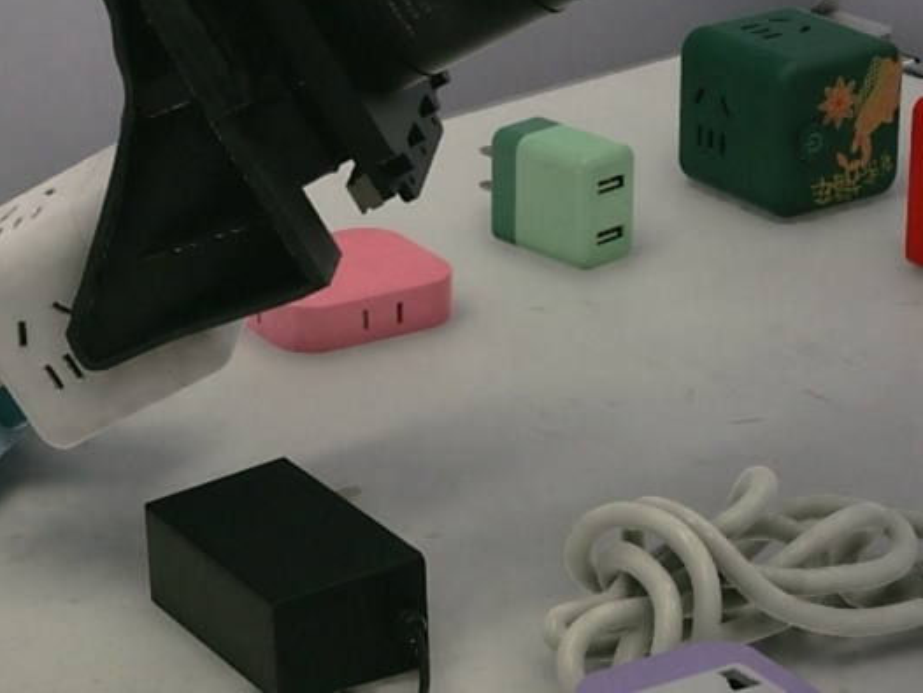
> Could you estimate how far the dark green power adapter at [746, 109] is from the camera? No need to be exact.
Around 117 cm.
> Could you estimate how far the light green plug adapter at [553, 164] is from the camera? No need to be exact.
Around 112 cm.
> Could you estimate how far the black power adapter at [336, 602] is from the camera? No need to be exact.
Around 84 cm.
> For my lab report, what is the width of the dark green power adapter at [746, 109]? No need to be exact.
Around 8 cm.
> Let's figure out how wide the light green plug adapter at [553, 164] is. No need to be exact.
Around 5 cm.
